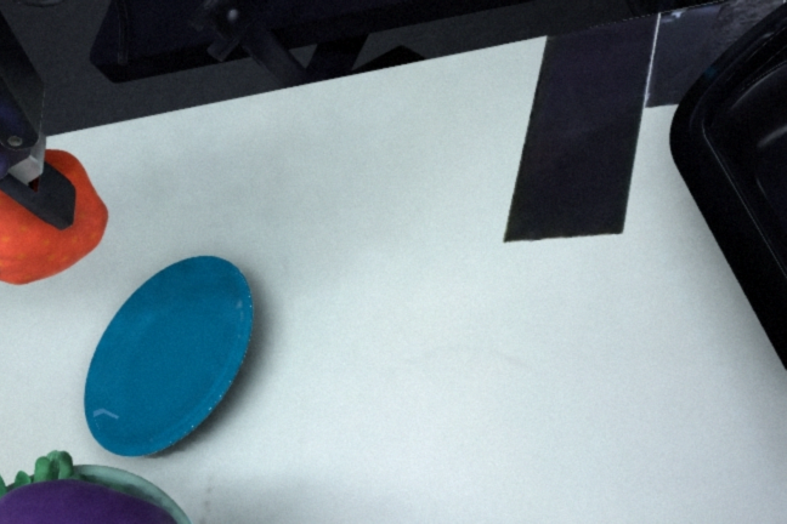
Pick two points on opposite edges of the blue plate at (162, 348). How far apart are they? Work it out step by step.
True size ≈ 9.8 cm
Edge pixels: (106, 449), (230, 263)
Size in the image = √((230 - 106)² + (449 - 263)²) = 224 px
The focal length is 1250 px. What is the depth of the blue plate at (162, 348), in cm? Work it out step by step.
Depth = focal length · true size / size in the image = 1250 · 9.8 / 224 = 54.7 cm
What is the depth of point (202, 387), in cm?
53.8
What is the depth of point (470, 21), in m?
1.76
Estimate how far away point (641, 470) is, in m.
0.42
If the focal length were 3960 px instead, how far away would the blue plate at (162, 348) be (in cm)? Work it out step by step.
Depth = focal length · true size / size in the image = 3960 · 9.8 / 224 = 173.2 cm
